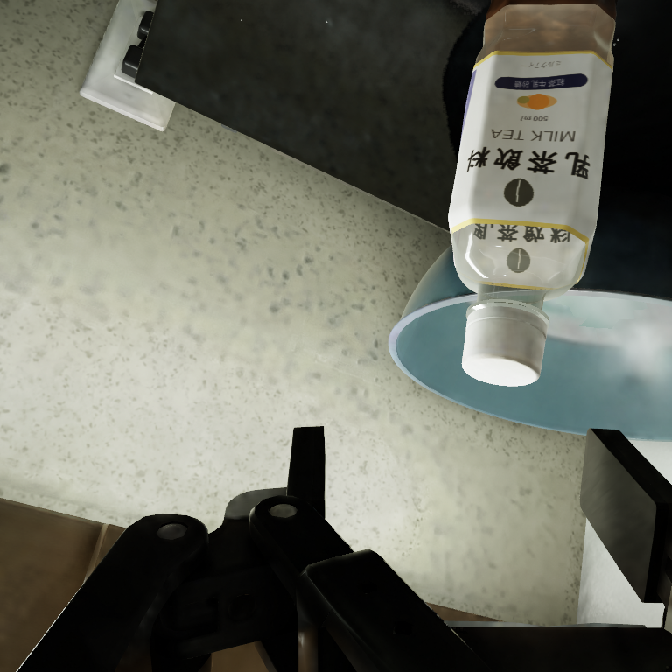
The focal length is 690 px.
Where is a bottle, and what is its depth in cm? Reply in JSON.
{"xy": [537, 224], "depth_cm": 26.4}
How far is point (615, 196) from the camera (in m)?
0.435
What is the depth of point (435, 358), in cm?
60.3
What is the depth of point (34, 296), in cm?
50.5
